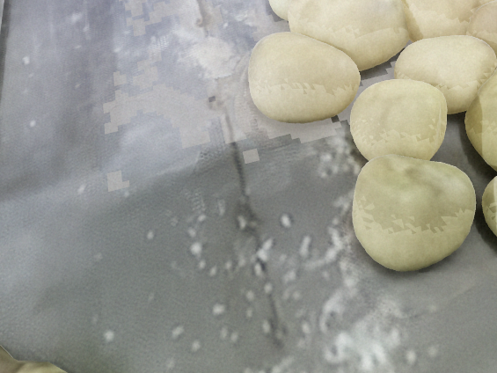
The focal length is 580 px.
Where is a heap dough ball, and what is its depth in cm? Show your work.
Pixel: (417, 197)
Endpoints: (352, 205), (471, 225)
Size in pixels = sqrt((471 - 352)^2 + (225 - 205)^2) = 121 px
Real size ≈ 6.1 cm
Distance from the camera = focal length * real size / size in pixels = 580 * 6.1 / 121 = 29.2 cm
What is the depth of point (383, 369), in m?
0.290
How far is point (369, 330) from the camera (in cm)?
30.2
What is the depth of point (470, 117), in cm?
34.9
